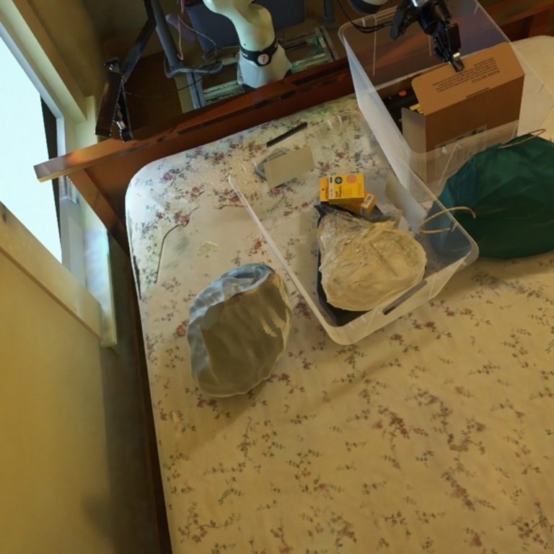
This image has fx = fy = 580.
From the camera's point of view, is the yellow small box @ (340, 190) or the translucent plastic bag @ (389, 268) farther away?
the yellow small box
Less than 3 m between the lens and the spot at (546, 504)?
yes
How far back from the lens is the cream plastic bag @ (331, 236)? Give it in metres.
1.44 m
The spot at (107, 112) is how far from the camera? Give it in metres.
1.29 m
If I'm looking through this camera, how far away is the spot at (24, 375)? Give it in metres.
1.34 m
